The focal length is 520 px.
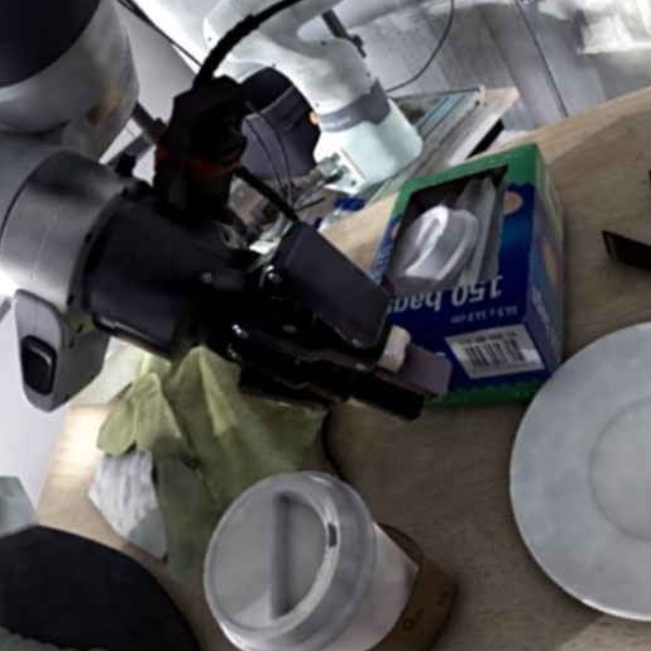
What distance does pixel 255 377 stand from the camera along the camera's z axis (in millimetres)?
296

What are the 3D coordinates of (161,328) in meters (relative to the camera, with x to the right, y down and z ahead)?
(-0.075, 0.000, 0.231)

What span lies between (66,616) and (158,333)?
0.210m

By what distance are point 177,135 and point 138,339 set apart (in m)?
0.106

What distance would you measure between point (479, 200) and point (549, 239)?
0.071 metres

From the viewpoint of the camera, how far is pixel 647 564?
208 mm

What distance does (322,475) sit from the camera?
0.765ft

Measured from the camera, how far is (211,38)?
2.278ft

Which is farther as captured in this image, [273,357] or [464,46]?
[464,46]

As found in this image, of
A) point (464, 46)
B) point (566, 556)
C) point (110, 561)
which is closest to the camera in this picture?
point (566, 556)

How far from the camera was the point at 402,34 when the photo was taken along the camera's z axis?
1.418 meters

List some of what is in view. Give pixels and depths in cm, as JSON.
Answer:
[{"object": "white cup lid", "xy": [417, 255], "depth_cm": 37.6}]

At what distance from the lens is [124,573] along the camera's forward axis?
0.373 m

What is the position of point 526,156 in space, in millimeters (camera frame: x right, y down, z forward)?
(153, -135, 373)

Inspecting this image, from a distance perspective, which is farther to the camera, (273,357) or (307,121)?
(307,121)

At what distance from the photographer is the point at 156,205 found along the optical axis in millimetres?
243

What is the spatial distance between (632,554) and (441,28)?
4.779 ft

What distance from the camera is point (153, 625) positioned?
325mm
